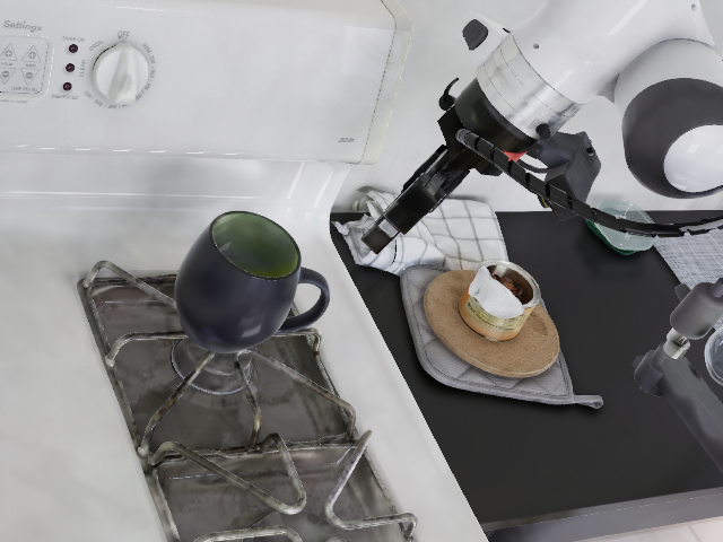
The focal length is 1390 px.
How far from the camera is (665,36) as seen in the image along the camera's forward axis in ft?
3.72

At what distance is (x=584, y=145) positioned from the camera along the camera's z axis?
1.23 meters

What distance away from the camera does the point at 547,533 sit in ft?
5.37

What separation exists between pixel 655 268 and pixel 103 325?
3.175ft

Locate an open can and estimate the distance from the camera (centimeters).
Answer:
(481,300), 167.2 centimeters

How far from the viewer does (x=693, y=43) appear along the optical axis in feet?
3.72

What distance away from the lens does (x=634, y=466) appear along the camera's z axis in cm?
167.8

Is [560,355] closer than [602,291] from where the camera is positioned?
Yes

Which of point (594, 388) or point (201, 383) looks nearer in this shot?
point (201, 383)

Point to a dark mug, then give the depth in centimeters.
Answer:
(246, 290), 120.3 centimeters

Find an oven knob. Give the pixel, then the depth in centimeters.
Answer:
[120,81], 121.1 centimeters

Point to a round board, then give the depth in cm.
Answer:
(531, 346), 174.2 cm

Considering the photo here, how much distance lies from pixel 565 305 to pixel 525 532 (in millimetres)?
375

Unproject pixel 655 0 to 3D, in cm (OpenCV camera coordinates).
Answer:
(23.0, -21.1, 108.8)

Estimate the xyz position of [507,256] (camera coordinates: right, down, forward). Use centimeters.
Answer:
(19.8, -1.9, 188.3)

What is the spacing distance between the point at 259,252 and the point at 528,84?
12.29 inches

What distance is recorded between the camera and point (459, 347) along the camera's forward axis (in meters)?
1.69

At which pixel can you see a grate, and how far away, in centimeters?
(275, 504), 116.3 centimeters

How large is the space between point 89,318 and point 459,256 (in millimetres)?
671

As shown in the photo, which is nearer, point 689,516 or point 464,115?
point 464,115

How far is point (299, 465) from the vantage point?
1279 mm

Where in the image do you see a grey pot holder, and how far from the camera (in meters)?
[437, 355], 1.678 meters

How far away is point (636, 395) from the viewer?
5.848 feet
